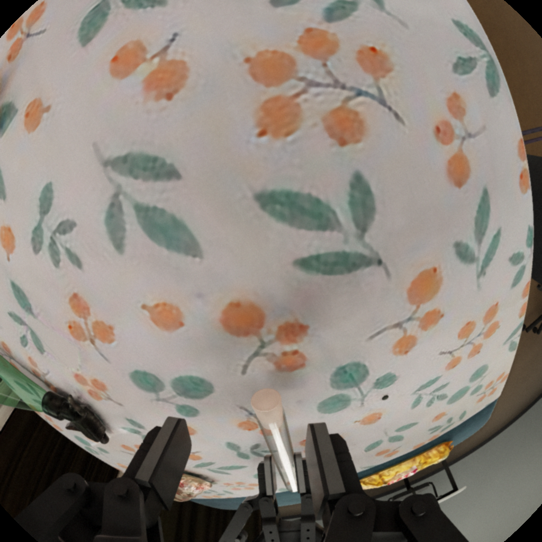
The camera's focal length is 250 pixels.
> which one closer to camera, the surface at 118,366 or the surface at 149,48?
the surface at 149,48
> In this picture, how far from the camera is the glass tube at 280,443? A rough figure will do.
roughly 6 inches
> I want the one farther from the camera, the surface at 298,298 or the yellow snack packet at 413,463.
the yellow snack packet at 413,463
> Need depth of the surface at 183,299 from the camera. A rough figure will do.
roughly 5 inches
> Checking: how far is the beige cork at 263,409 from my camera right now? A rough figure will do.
roughly 5 inches
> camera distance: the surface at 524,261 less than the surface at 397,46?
no
